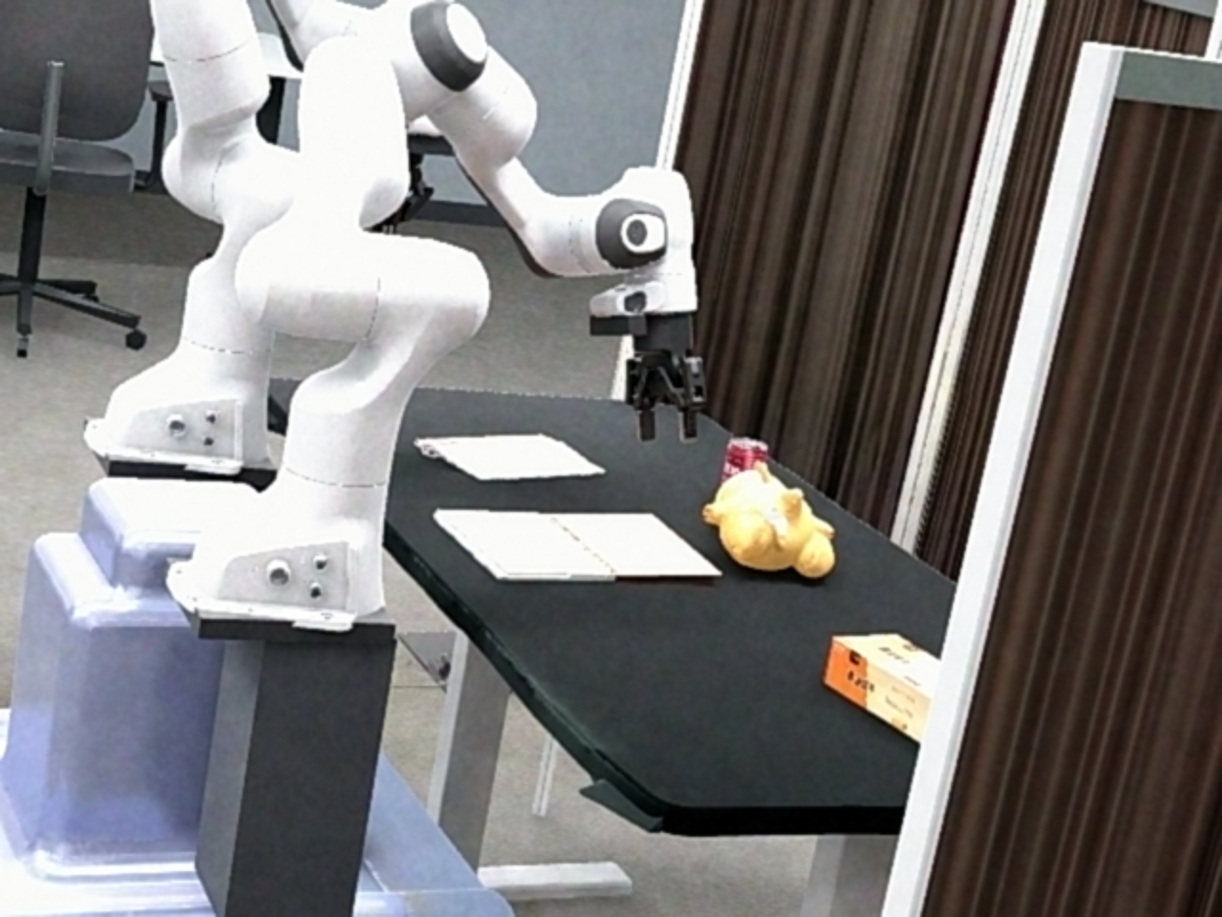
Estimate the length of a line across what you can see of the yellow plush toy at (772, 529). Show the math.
Real size ≈ 11.1 cm
Edge pixels: (740, 563), (802, 500)
Apparent size = √((802 - 740)² + (563 - 500)²) = 88 px
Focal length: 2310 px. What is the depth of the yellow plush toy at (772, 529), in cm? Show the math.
Distance from the camera = focal length × real size / apparent size = 2310 × 11.1 / 88 = 291.4 cm
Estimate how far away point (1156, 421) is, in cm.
154.1
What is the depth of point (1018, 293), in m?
3.431
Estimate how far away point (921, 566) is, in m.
2.964
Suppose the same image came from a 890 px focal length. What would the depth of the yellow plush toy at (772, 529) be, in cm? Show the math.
Distance from the camera = focal length × real size / apparent size = 890 × 11.1 / 88 = 112.3 cm
